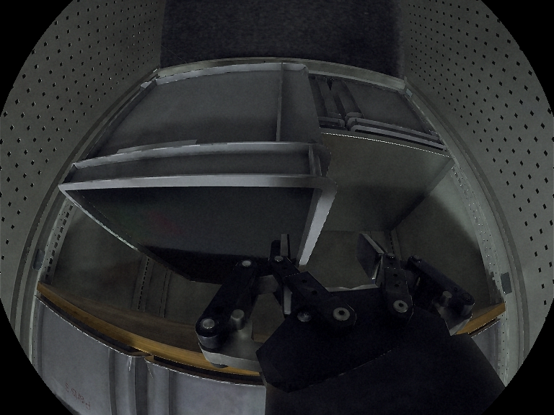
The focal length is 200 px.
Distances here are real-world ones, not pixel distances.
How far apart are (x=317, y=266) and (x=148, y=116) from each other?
0.883m

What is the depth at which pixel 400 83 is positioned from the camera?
740mm

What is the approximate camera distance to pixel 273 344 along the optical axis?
0.197 feet

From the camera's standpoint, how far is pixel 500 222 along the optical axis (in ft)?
0.958

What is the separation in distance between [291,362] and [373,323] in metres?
0.037

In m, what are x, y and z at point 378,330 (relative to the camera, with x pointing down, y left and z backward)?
(0.048, -0.039, -0.061)

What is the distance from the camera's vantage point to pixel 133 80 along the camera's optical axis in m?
0.540

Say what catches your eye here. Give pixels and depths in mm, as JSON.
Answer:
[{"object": "crate", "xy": [207, 212], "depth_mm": 246}]

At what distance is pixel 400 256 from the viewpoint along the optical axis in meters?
0.860

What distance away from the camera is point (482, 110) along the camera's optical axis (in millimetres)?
287

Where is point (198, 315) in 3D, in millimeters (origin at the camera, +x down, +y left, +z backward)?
(488, 358, -770)

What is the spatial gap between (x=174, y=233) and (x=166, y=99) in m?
0.247

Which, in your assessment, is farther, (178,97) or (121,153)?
(178,97)

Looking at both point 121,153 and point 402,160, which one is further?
point 402,160

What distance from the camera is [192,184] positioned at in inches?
6.77

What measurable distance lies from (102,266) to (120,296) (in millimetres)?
176

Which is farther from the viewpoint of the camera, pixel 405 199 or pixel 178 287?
pixel 178 287

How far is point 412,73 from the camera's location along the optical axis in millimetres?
598
